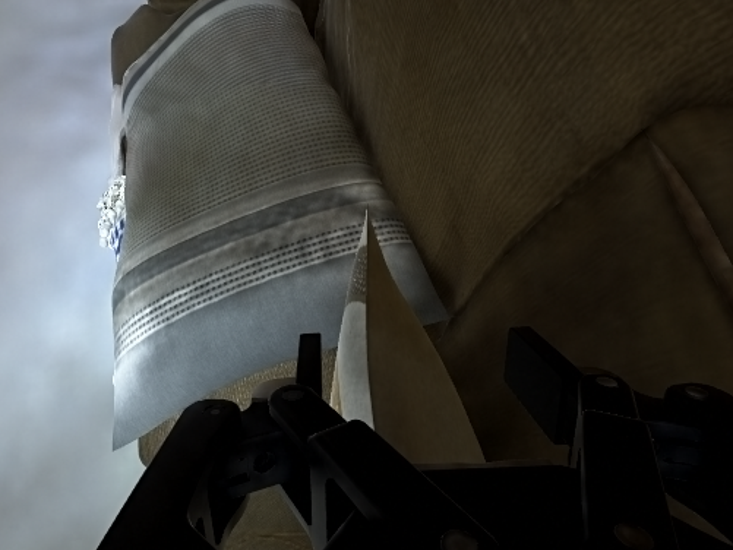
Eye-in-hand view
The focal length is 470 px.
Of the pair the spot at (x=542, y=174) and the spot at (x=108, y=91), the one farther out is the spot at (x=108, y=91).
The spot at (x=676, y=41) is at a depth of 7.8 inches.
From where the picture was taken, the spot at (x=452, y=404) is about 9.8 inches away.
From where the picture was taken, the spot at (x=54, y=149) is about 52.9 inches away.
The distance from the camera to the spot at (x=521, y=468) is 3.8 inches.
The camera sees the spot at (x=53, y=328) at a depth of 42.5 inches.
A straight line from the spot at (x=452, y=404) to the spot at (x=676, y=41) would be 7.2 inches long.
